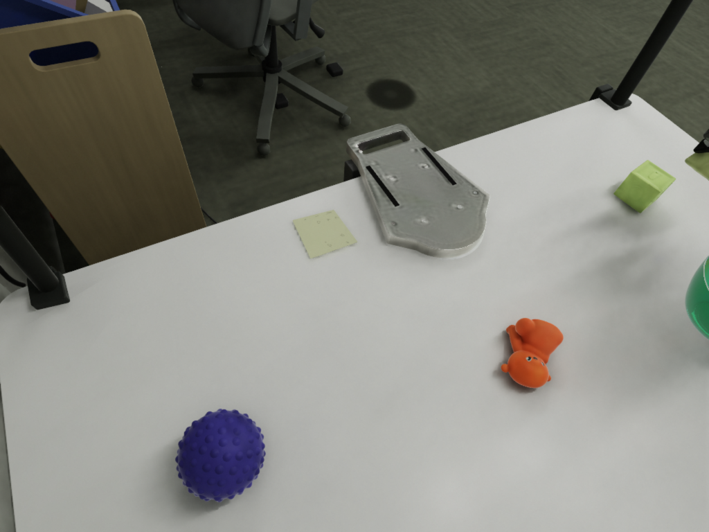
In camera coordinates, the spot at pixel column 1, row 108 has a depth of 28.5 inches.
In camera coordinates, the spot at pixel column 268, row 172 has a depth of 69.1 inches.
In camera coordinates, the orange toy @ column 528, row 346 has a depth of 22.5 inches.
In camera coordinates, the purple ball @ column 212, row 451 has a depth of 16.5 inches.
